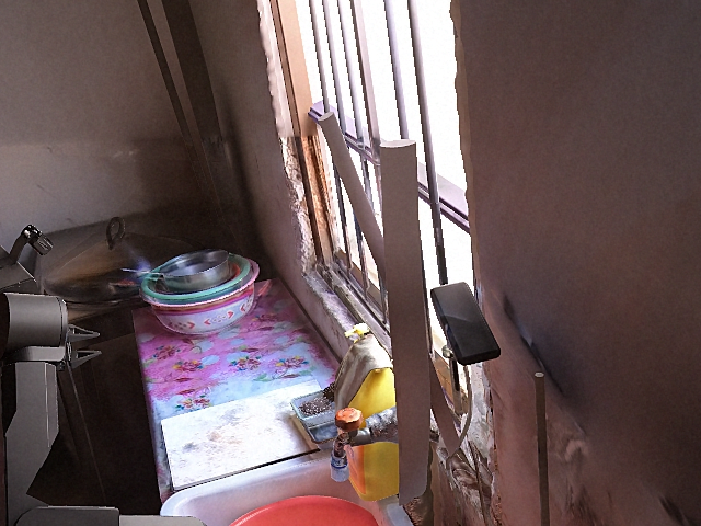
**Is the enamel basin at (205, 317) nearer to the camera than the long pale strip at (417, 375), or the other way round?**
long pale strip

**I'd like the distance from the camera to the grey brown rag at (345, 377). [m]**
1.78

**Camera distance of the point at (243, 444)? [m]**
2.01

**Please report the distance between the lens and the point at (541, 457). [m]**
0.95

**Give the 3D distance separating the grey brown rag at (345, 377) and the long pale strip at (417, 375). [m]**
0.63

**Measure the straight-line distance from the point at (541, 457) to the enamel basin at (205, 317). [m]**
1.66

